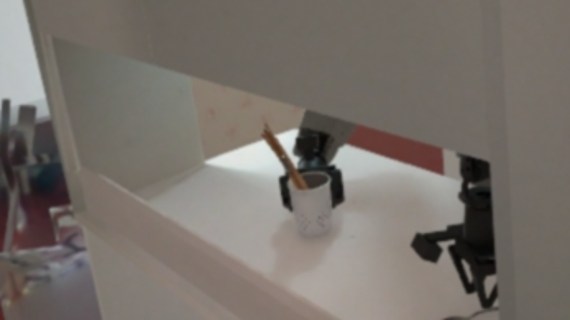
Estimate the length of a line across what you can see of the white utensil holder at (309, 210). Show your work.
Actual size ~ 12.6 cm
Opposite edges: (308, 172), (313, 237)
Size in the image = sqrt((313 - 308)**2 + (237 - 172)**2) = 65 px
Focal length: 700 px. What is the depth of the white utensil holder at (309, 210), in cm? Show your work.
Depth = focal length * actual size / size in the image = 700 * 12.6 / 65 = 135.7 cm
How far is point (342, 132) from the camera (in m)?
1.525
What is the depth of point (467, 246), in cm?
98.4
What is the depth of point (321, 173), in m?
1.346
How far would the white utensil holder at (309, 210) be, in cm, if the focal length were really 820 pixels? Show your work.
Depth = focal length * actual size / size in the image = 820 * 12.6 / 65 = 159.0 cm
